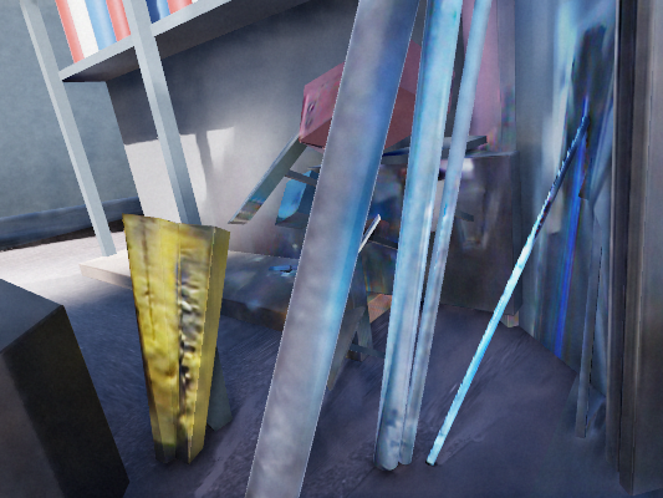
Determine the distance from the blue-grey pipe at (433, 290) to the blue pipe at (419, 202). I need it in metres. 0.104 metres
Determine the distance from the thin light blue rod at (450, 415) to the grey pipe at (320, 247). I need it in metres. 0.256 metres
Determine the distance from the spot at pixel (239, 430) to the yellow tapered panel at (198, 394). I need it in metres. 0.083 metres
Determine the distance from the spot at pixel (98, 278) to the spot at pixel (479, 370). I need it in metres. 1.238 metres
Determine the distance from the spot at pixel (243, 314) to the spot at pixel (542, 412). I need it in metres. 0.602 metres
